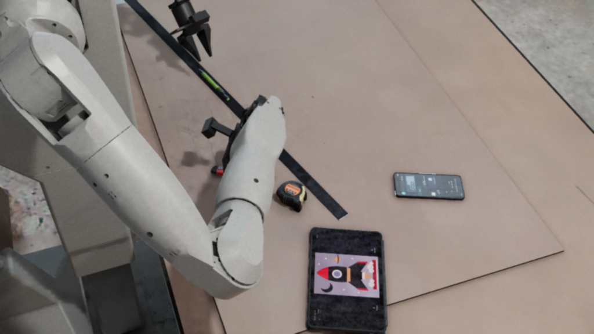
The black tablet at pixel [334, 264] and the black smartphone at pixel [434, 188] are 0.35 meters apart.
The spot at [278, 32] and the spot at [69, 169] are 0.89 meters apart.
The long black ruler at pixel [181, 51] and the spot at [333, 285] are 0.88 meters apart.
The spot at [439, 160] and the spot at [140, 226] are 0.93 meters apart.
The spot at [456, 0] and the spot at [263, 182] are 1.27 meters apart.
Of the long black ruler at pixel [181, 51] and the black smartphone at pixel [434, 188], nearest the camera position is the black smartphone.
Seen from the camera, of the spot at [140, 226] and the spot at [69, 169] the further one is the spot at [69, 169].
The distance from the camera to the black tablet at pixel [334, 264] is 1.49 meters.
